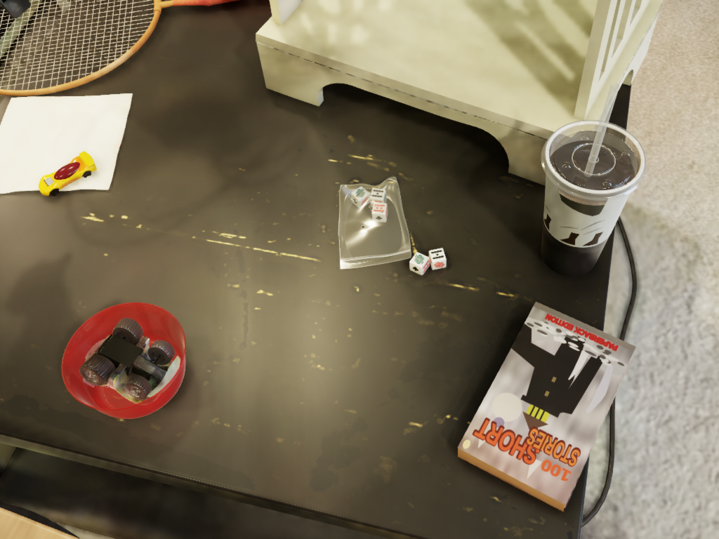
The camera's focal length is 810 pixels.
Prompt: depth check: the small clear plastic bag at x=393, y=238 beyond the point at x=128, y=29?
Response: no

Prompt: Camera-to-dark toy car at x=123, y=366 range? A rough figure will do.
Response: 77 cm

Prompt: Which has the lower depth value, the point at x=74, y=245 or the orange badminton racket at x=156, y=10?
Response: the point at x=74, y=245

